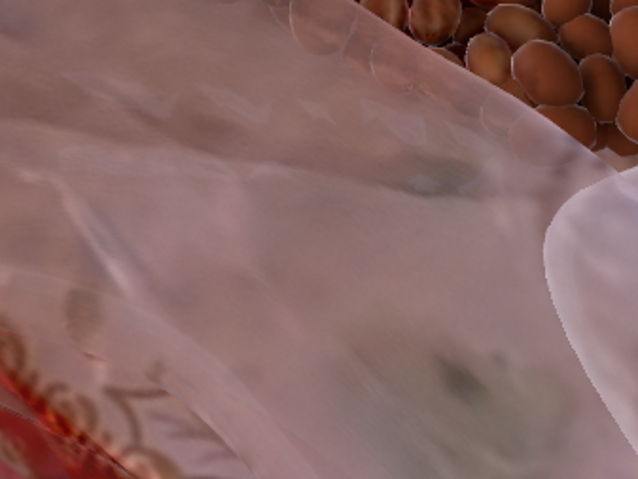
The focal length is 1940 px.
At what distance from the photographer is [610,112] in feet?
0.764

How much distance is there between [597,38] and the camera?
9.31 inches

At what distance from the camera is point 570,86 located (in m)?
0.231

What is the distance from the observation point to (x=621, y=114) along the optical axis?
232mm

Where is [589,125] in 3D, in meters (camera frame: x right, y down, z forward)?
(0.032, -0.013, 0.230)

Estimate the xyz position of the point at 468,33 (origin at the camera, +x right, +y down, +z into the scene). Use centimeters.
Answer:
(1.9, -2.6, 24.2)

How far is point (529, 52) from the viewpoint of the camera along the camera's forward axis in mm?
233

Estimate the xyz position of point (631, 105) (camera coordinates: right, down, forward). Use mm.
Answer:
(37, -16, 231)

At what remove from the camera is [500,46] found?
236mm

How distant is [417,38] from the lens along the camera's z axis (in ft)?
0.788

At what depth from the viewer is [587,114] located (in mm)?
231

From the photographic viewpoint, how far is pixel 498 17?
9.38 inches
